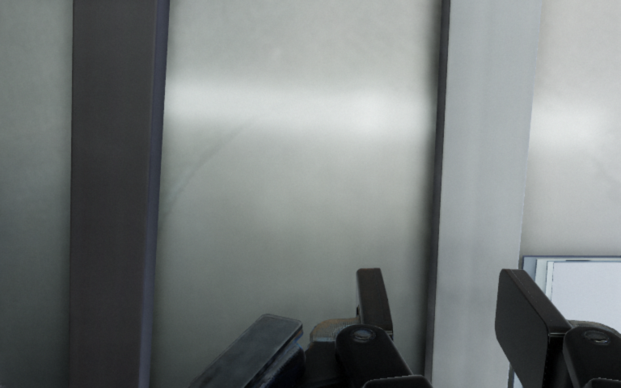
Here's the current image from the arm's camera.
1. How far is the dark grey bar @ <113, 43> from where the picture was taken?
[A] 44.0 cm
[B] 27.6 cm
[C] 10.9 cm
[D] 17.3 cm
[D] 17.3 cm
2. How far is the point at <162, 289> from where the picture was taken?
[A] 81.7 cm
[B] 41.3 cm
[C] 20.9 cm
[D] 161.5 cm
[C] 20.9 cm
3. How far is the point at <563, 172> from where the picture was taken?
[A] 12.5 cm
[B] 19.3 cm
[B] 19.3 cm
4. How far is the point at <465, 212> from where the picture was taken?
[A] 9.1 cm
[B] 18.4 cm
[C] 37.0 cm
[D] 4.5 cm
[B] 18.4 cm
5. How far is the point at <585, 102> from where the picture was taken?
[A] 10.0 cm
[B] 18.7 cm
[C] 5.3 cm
[B] 18.7 cm
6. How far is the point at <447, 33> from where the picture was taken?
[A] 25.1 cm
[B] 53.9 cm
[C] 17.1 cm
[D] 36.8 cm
[C] 17.1 cm
